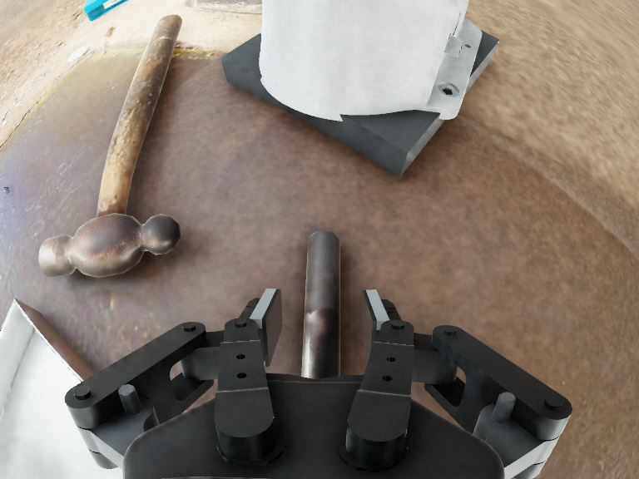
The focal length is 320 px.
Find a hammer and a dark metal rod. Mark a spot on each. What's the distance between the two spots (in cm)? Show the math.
Hammer: pixel (92, 244), depth ≈ 15.8 cm
Dark metal rod: pixel (324, 313), depth ≈ 15.5 cm
Difference in the image plane ≈ 13.9 cm
Depth difference = 15.8 − 15.5 = 0.3 cm
Straight-line distance = √(difference in the image plane² + depth difference²) = √(13.9² + 0.3²) = 13.9 cm
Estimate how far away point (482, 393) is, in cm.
7.8
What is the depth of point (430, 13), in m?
0.136
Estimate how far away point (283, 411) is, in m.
0.069
